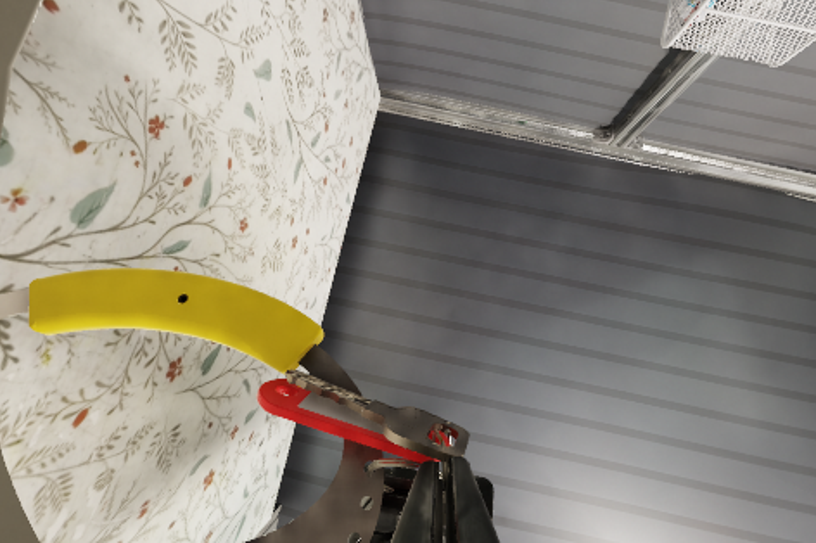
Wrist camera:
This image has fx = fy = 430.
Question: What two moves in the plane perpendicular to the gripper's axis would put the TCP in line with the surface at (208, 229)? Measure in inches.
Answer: Left: 7.2 in, down: 1.1 in

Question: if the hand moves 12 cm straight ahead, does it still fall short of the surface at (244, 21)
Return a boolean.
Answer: True

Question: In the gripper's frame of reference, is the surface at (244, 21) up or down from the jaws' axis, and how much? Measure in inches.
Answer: Up: 4.8 in

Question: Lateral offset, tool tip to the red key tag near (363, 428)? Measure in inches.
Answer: Left: 0.8 in

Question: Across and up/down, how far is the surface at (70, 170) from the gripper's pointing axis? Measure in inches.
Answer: Left: 7.1 in, up: 1.6 in

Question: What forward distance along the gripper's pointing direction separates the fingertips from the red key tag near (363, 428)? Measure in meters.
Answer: Approximately 0.010 m

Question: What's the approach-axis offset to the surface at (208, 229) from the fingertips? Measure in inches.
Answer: Approximately 9.5 in

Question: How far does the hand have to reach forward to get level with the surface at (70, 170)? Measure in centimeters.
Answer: Approximately 13.4 cm

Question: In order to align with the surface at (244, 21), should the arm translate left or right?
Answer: Left

